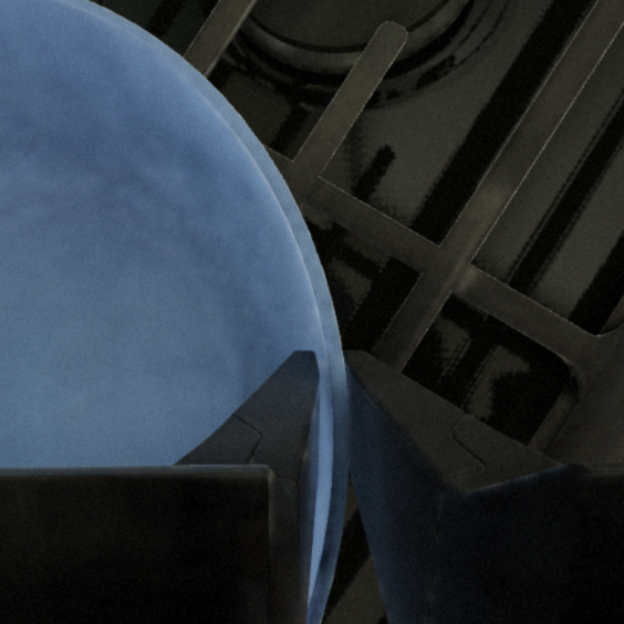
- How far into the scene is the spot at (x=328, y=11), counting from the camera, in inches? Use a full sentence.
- Looking through the camera, the spot at (x=328, y=11) is about 8.5 inches away.
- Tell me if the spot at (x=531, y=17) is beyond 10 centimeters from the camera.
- Yep
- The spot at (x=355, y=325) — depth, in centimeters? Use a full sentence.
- In this image, the depth of the spot at (x=355, y=325) is roughly 22.7 centimeters.
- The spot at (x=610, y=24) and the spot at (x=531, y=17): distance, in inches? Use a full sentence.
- The vector from the spot at (x=610, y=24) to the spot at (x=531, y=17) has a length of 2.8 inches.
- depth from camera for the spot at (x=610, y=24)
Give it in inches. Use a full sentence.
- The distance between the lens and the spot at (x=610, y=24) is 6.6 inches.
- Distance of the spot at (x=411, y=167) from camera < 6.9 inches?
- Nope
